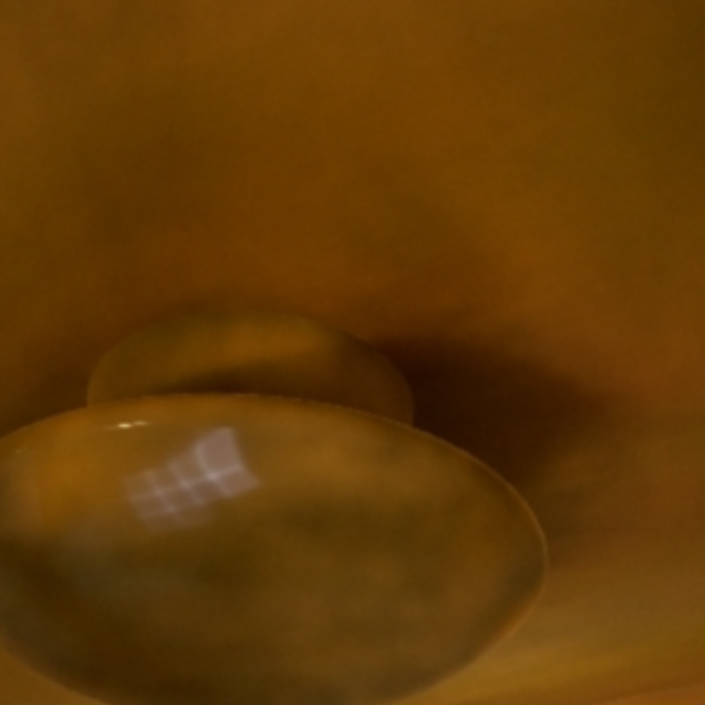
Operator: Tell me which way, left or right, the TCP should go for point [675, 470].
Robot: Right
Operator: Gripper-to-point [595, 510] alignment offset, please. Measure in cm. No need to be exact. Don't use digits.
Robot: Three centimetres to the right; zero centimetres up
Operator: Still short of point [595, 510] after the jaws advance 5 centimetres straight ahead?
Robot: No
Operator: With 2.9 centimetres more along my pointing direction, would I still be short of point [675, 470]?
Robot: No
